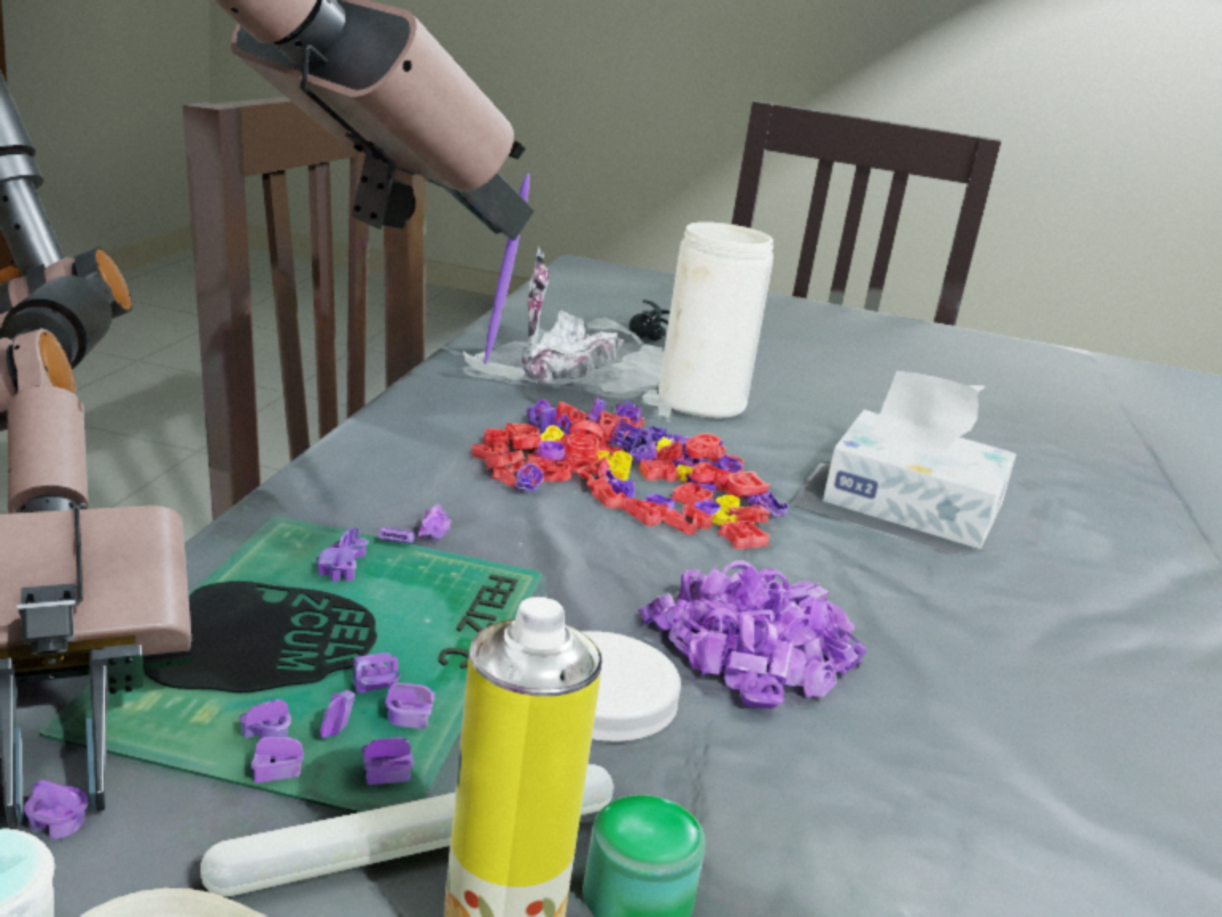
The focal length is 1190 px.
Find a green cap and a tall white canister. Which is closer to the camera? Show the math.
Green cap: pixel (638, 858), depth ≈ 58.4 cm
Tall white canister: pixel (704, 333), depth ≈ 124.3 cm
Comparison: 58.4 < 124.3
Closer to the camera: green cap
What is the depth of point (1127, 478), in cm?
128.2
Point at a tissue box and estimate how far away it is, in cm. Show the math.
Location: (961, 481)
Endpoints: (849, 427), (1010, 476)
Size in pixels = √((1010 - 849)² + (476 - 427)²) = 168 px
True size ≈ 15.4 cm
Distance from the camera = focal length · true size / size in pixels = 1190 · 15.4 / 168 = 109.1 cm
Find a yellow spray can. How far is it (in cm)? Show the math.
Location: (522, 779)
Endpoints: (459, 753), (586, 766)
Size in pixels = √((586 - 459)² + (766 - 753)²) = 128 px
True size ≈ 5.6 cm
Distance from the camera = focal length · true size / size in pixels = 1190 · 5.6 / 128 = 52.1 cm
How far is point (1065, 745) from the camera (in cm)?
79.9
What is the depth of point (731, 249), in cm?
120.9
